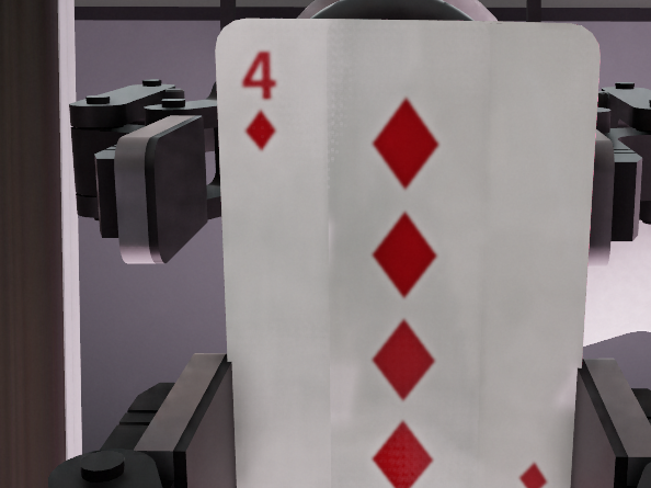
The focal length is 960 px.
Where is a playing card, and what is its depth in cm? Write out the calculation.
Position in the image: (414, 152)
Endpoints: (223, 253), (588, 253)
Apparent size = 588 - 223 = 365 px
Actual size ≈ 5.5 cm
Distance = focal length × actual size / apparent size = 960 × 5.5 / 365 = 14.5 cm
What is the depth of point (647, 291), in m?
0.394
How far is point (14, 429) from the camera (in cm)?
104.4
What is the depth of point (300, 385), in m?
0.153
